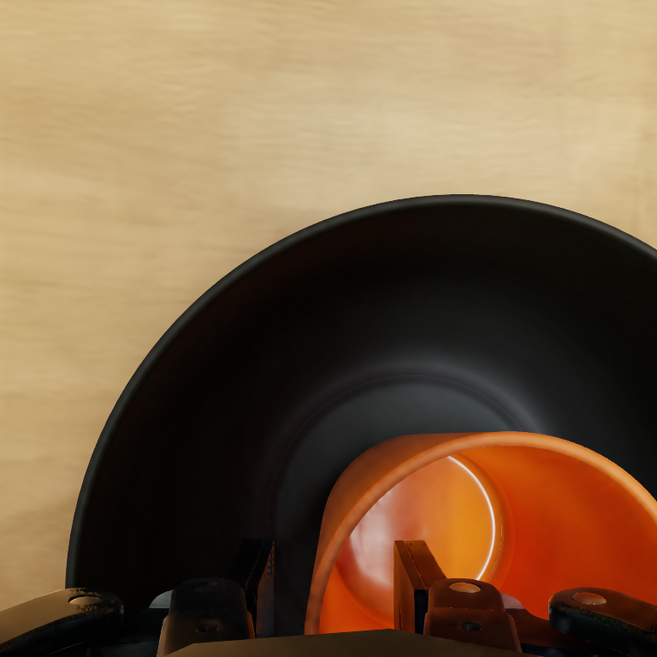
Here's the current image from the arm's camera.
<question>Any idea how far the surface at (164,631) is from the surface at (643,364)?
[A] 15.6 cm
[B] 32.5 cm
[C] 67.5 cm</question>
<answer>A</answer>
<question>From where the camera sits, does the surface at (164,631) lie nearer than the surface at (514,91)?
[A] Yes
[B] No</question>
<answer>A</answer>
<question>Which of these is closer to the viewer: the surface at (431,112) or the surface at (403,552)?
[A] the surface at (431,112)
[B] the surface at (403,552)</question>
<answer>B</answer>
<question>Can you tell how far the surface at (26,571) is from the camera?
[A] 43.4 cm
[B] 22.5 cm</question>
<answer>B</answer>
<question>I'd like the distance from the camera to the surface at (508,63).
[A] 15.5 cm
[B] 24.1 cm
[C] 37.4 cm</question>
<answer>B</answer>
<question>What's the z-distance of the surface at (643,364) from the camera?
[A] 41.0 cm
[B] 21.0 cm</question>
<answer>B</answer>
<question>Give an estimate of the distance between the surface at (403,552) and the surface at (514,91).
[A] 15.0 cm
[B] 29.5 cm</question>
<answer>A</answer>
